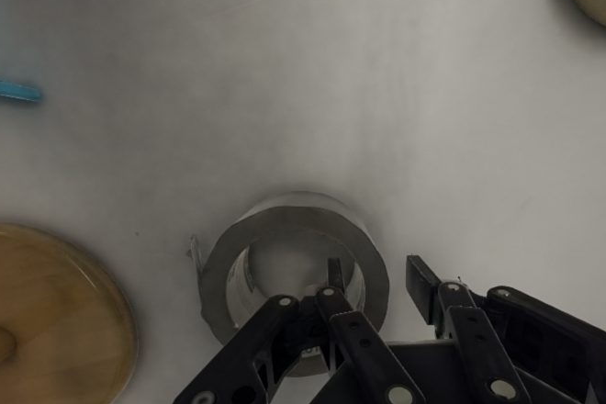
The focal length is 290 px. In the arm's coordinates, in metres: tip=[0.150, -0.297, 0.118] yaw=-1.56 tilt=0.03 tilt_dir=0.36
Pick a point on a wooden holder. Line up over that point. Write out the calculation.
Wooden holder: pixel (8, 365)
Spot straight below the gripper: (362, 251)
Gap right in the picture: about -0.247 m
Gap up in the picture: about -0.069 m
Picture right, in the arm's axes = (cos(yaw), sin(yaw)) = (cos(-1.56), sin(-1.56)) = (0.011, -1.000)
Picture up, in the arm's axes = (-sin(yaw), cos(yaw)) = (1.000, 0.011)
Move = gap right * picture right + gap up * picture up = -0.247 * (0.011, -1.000) + (-0.069) * (1.000, 0.011) = (-0.072, 0.246) m
Goal = tip + move = (0.150, -0.297) + (-0.072, 0.246) = (0.078, -0.051) m
Length of the move = sqrt((-0.072)^2 + 0.246^2) = 0.256 m
Lined up to begin with (within 0.02 m)? 0.256 >= 0.02, so no
